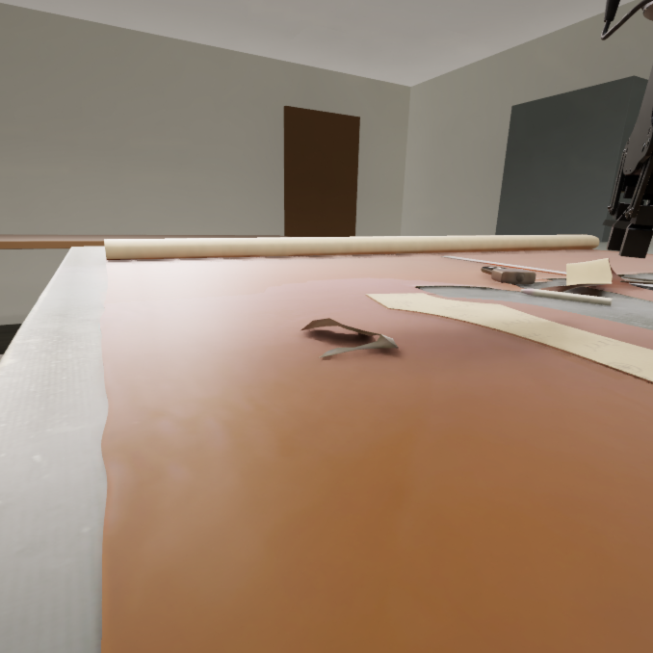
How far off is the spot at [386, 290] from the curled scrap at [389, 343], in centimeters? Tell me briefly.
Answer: Approximately 24.3 cm.
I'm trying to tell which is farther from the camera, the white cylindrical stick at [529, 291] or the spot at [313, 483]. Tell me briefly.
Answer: The white cylindrical stick at [529, 291], by depth.
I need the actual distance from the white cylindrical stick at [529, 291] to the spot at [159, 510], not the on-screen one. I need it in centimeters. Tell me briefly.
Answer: Straight line: 47.8 cm.
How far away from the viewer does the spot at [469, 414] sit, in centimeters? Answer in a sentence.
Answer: The depth is 18.5 cm.
